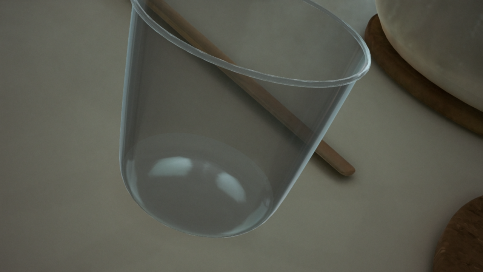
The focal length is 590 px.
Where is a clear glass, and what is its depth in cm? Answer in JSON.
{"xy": [236, 94], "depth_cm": 15.4}
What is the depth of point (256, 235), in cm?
20.8
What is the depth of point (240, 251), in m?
0.199
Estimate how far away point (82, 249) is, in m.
0.179
